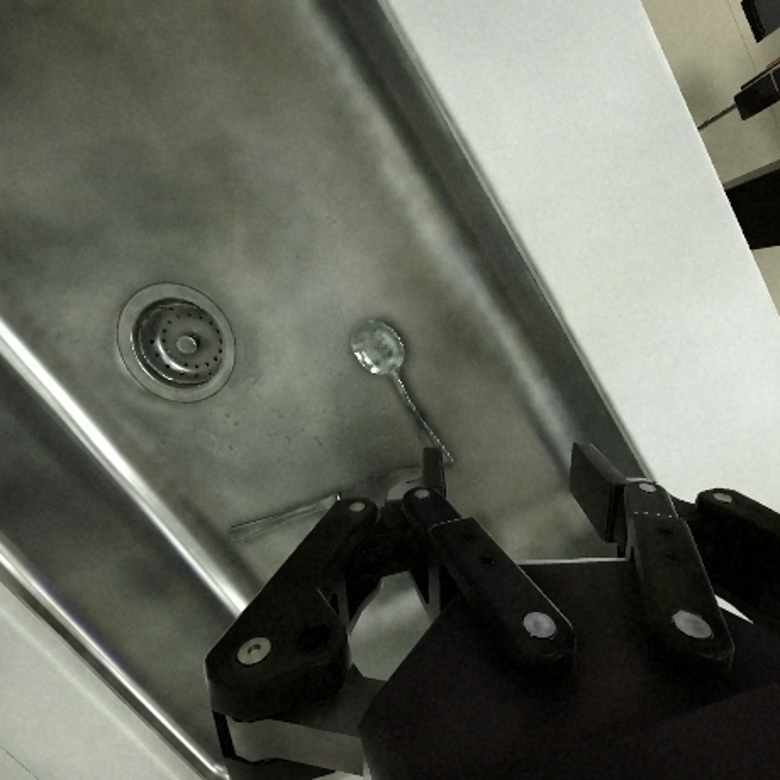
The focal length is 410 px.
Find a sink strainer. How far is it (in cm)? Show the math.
Position in the image: (197, 343)
Endpoints: (181, 303), (181, 382)
Apparent size = 382 − 303 = 79 px
Real size ≈ 7.7 cm
Depth = focal length × real size ÷ apparent size = 410 × 7.7 ÷ 79 = 40.0 cm
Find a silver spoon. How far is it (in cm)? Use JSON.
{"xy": [367, 338], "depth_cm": 36.4}
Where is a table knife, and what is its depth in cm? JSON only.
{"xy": [321, 504], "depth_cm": 41.2}
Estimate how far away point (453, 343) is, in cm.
36.8
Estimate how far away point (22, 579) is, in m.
0.30
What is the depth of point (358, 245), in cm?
35.2
